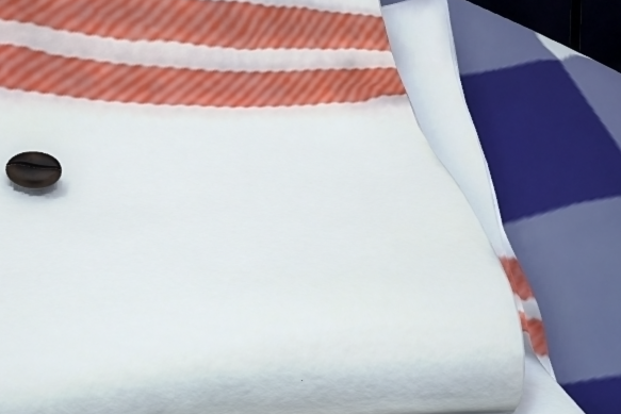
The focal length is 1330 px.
**Question:** If you measured the coffee bean @ 25,163 with a tape, what would you get along its longest side?
**Answer:** About 10 millimetres.

